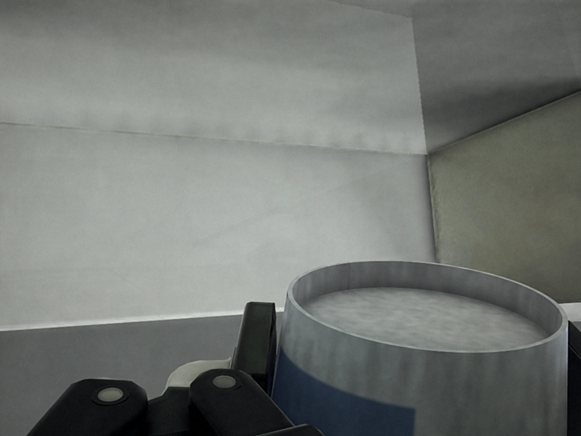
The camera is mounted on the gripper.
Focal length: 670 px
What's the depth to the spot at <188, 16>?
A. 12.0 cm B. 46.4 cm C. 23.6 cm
C.
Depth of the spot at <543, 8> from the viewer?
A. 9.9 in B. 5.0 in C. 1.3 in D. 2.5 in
A.
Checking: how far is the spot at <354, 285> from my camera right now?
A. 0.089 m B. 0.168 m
B.
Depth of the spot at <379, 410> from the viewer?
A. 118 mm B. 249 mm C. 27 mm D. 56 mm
A.
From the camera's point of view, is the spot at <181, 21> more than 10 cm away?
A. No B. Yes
B.
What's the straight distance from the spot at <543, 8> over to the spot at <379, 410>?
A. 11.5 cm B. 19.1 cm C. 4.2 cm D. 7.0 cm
B.
